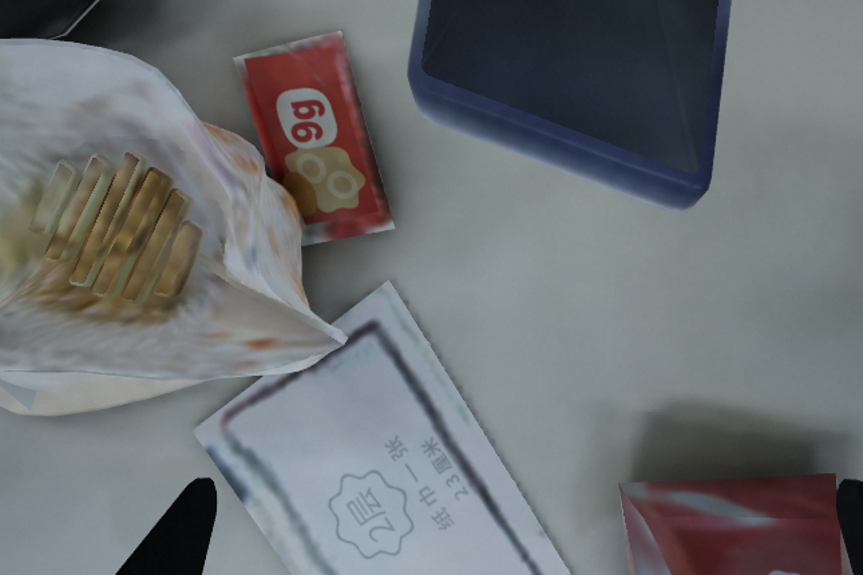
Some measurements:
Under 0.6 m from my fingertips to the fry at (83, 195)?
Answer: yes
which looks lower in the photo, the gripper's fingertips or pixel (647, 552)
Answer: pixel (647, 552)
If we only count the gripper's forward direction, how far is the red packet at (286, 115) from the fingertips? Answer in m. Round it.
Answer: 0.22
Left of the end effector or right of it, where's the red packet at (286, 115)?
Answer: left
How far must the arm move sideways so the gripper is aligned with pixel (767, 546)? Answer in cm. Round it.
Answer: 11 right
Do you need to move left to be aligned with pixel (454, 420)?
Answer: yes
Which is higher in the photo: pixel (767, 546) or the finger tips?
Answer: the finger tips
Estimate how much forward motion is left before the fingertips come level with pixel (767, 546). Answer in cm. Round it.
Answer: 10
